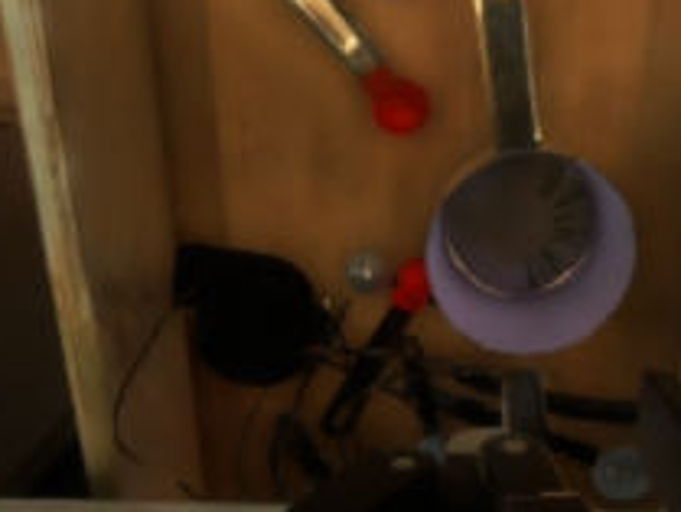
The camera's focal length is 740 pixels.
how far away is the surface at [330, 285] from the camera in this shot
(a) 35.3 cm
(b) 21.4 cm
(c) 7.9 cm
(d) 13.0 cm
Answer: a
Of the surface at [118, 415] and the surface at [246, 461], which is a longer way from the camera?
(a) the surface at [246, 461]
(b) the surface at [118, 415]
Answer: a
the surface at [610, 327] further from lens than the surface at [516, 125]
(a) No
(b) Yes
Answer: b
Find the distance between the surface at [653, 161] and the camera.
(a) 31.1 cm
(b) 20.0 cm
Answer: a
I want to know how far the surface at [118, 415] is from the surface at [330, 285].
(a) 6.1 cm
(b) 3.4 cm
(c) 19.1 cm
(d) 10.8 cm
Answer: d
i need the depth for the surface at [395, 21]
(a) 54.9 cm
(b) 30.9 cm
Answer: b
distance the surface at [246, 461] and the surface at [653, 161]
(a) 6.6 cm
(b) 12.9 cm
(c) 25.1 cm
(d) 48.9 cm
Answer: c
